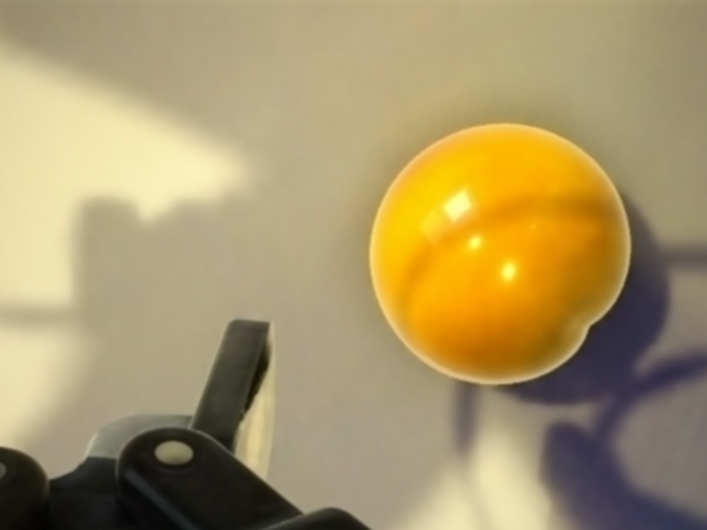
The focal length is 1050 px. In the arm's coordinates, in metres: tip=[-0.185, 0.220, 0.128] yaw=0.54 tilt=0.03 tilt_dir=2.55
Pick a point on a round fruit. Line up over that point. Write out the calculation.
Round fruit: pixel (536, 215)
Spot straight below the gripper: (508, 252)
Offset right in the image ≈ 0.005 m
Offset up in the image ≈ 0.007 m
Image right, in the arm's axes = (cos(yaw), sin(yaw)) = (cos(0.54), sin(0.54)) = (0.858, 0.514)
Image up, in the arm's axes = (-sin(yaw), cos(yaw)) = (-0.514, 0.858)
Move = offset right · image right + offset up · image up = 0.005 · (0.858, 0.514) + 0.007 · (-0.514, 0.858) = (0.001, 0.009) m
New position = tip + move = (-0.185, 0.220) + (0.001, 0.009) = (-0.184, 0.229) m
Distance to move = √(0.001² + 0.009²) = 0.009 m
Lined up before moving (within 0.02 m)? 0.009 < 0.02, so yes
